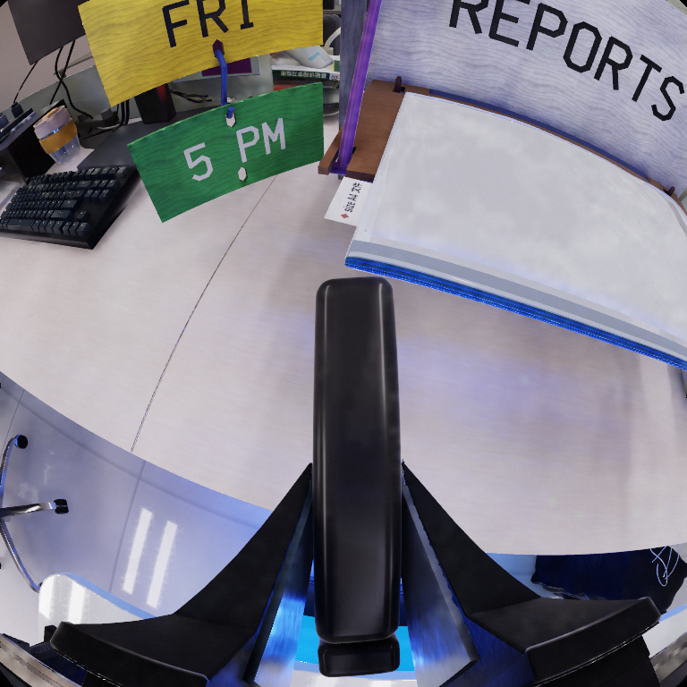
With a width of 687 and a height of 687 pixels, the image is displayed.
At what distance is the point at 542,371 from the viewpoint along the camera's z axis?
270 mm

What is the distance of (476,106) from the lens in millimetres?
244

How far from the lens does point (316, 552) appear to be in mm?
69

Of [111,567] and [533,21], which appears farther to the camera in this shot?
[111,567]

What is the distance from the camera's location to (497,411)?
25.2cm

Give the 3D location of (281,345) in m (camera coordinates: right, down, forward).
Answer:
(-0.052, 0.002, 0.276)

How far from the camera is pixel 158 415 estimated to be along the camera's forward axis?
24.4 cm

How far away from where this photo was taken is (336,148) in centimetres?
18.9

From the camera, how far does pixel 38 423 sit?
3.025 ft

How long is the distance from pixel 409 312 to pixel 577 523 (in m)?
0.248

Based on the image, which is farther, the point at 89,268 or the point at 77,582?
the point at 89,268

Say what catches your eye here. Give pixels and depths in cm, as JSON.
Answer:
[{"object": "file bag", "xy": [508, 218], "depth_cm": 15.6}, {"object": "cup", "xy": [55, 125], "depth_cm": 37.7}, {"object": "stapler", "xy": [364, 506], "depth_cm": 7.1}, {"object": "green plaque", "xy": [279, 132], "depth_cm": 28.2}, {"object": "black keyboard", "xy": [70, 214], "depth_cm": 32.8}, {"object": "purple rod", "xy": [368, 35], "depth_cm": 15.1}]

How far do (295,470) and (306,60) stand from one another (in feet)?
2.144

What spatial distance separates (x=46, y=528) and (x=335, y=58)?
1.685 m

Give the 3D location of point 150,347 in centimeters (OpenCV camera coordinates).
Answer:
(-17.9, 0.4, 27.2)

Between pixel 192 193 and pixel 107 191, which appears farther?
pixel 107 191

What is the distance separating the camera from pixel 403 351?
0.906 feet

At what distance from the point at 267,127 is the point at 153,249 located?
0.187 meters
